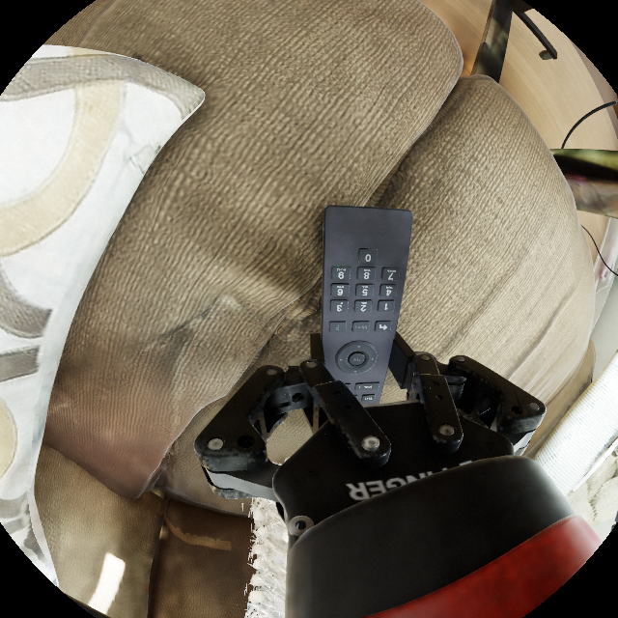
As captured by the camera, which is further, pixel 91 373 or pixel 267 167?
pixel 91 373

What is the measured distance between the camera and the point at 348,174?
13.1 cm

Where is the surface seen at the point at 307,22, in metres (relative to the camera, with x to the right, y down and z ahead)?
(-0.001, -0.166, 0.083)

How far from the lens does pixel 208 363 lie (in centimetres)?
17.1

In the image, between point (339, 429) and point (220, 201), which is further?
point (220, 201)

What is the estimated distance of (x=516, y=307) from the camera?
189mm

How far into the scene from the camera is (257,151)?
0.379 ft

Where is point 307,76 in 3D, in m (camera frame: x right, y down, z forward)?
(-0.001, -0.127, 0.101)

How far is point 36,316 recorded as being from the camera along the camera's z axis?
74 mm

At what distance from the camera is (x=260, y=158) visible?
0.118 m

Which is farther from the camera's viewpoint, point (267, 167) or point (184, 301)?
point (184, 301)

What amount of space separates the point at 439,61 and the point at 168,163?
0.195 meters

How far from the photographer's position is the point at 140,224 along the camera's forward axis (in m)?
0.116

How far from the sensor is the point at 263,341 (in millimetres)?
196

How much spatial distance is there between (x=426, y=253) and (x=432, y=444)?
0.464 ft

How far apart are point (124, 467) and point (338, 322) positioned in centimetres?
30.0

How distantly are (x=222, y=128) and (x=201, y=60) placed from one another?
0.164 feet

